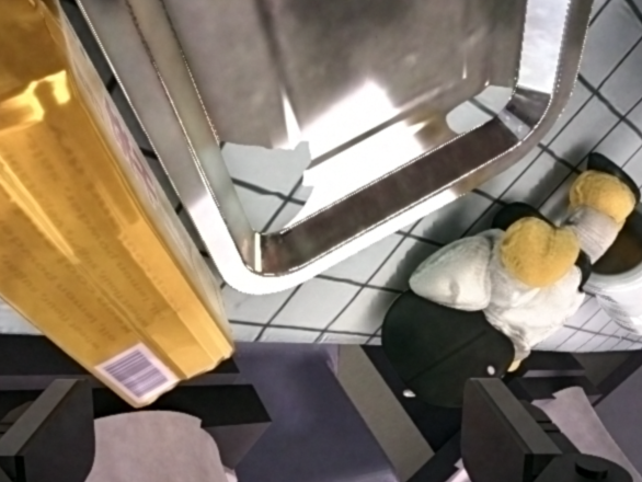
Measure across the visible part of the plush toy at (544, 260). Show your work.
True span: about 16.1 cm
Edge pixels: (394, 368), (640, 193)
Apparent span = sqrt((640 - 394)^2 + (368 - 193)^2) = 302 px
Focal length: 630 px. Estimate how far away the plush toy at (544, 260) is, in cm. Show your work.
Depth = focal length * true span / apparent span = 630 * 16.1 / 302 = 33.6 cm
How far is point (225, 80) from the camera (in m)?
0.215
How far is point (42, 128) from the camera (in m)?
0.147
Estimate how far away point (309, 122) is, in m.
0.246
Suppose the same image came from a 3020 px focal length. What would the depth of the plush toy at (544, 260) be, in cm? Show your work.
Depth = focal length * true span / apparent span = 3020 * 16.1 / 302 = 161.0 cm
